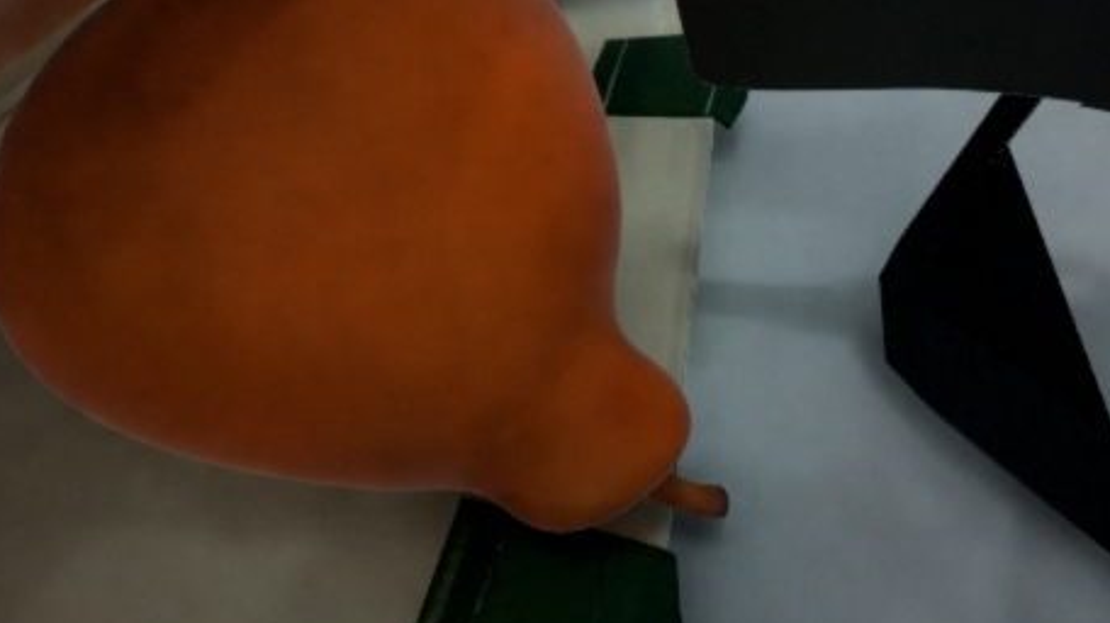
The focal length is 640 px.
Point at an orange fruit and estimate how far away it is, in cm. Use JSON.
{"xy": [402, 237], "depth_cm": 6.1}
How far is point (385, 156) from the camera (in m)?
0.059
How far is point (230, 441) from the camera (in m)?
0.073
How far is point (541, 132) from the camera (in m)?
0.070
